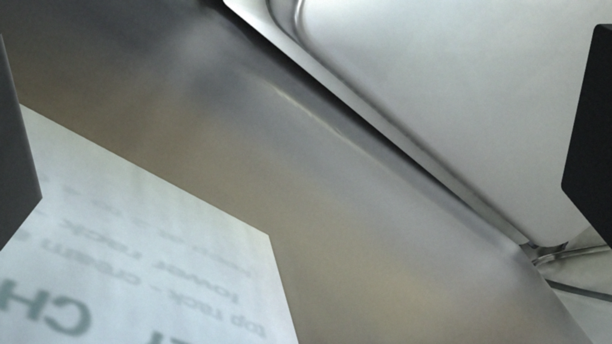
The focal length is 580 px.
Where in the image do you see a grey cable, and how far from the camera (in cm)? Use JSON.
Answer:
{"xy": [536, 261], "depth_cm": 77.3}

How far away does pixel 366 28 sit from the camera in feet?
1.53

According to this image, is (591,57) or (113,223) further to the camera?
(113,223)

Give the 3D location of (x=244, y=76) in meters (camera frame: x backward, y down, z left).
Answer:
(-0.420, -0.069, 0.045)

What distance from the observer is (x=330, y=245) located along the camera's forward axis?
1.015 ft

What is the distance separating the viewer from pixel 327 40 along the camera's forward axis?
0.47 metres

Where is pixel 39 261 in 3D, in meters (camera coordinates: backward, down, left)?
(-0.155, 0.024, 0.071)

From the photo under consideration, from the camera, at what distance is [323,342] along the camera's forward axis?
232 millimetres

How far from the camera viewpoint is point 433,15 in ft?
1.55

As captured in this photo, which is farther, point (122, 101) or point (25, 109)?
point (122, 101)

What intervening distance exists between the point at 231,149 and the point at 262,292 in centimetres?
10.2

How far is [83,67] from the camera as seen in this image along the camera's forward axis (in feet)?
0.83

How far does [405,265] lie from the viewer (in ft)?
1.23

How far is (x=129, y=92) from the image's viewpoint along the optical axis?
0.27 metres

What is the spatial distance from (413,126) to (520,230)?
0.746ft

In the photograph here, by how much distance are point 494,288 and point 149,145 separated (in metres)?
0.37

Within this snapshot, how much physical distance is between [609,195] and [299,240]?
21.0 centimetres

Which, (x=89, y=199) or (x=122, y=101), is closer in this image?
(x=89, y=199)
